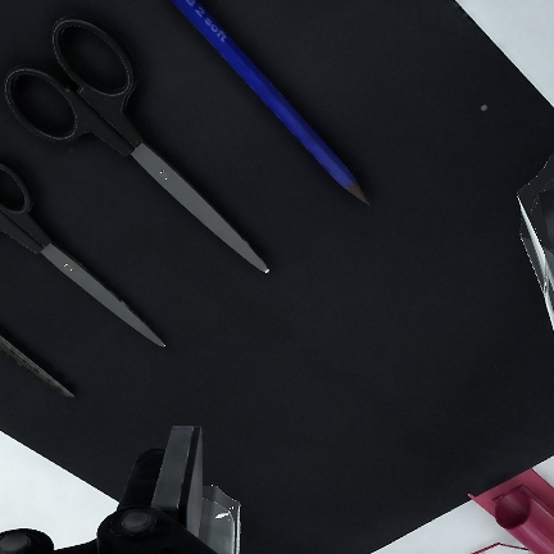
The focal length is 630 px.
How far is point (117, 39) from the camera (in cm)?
27.4
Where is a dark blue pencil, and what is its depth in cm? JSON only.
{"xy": [331, 163], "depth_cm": 29.1}
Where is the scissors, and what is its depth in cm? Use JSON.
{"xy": [91, 104], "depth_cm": 28.8}
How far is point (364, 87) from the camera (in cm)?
27.9
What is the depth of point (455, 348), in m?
0.35
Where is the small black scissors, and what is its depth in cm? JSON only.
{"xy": [44, 244], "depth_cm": 33.3}
